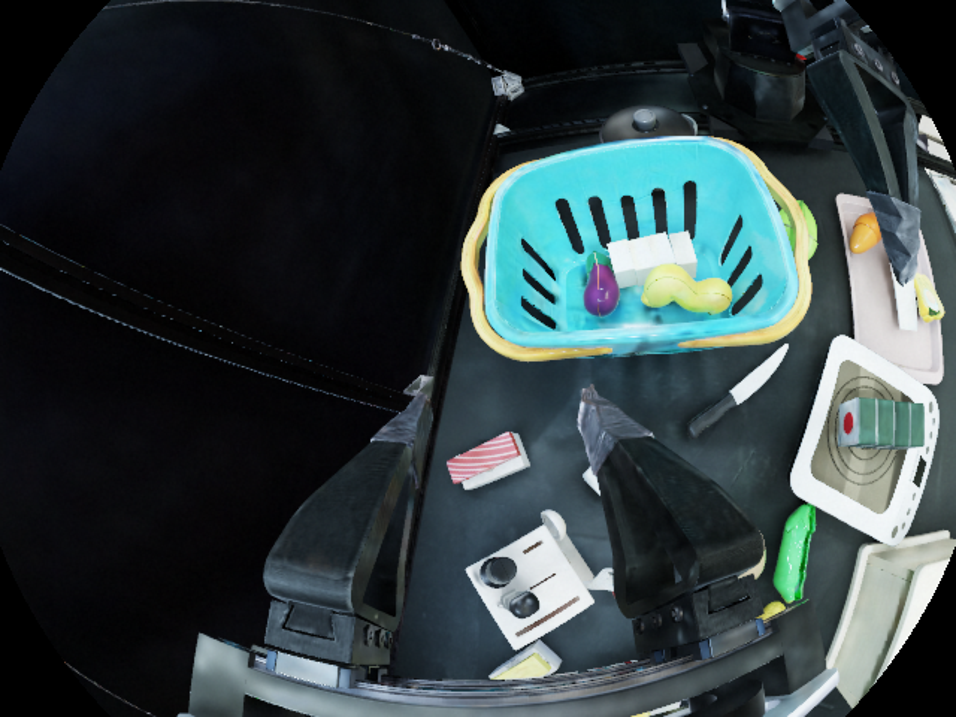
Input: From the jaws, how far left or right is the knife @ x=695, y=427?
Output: Should be 19 cm right.
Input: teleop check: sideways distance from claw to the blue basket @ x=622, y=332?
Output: That's 8 cm right.
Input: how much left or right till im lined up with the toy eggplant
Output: About 11 cm right, I think.
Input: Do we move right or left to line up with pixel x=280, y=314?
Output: From what I can see, left.
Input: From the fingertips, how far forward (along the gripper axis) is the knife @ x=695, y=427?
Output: Approx. 7 cm.
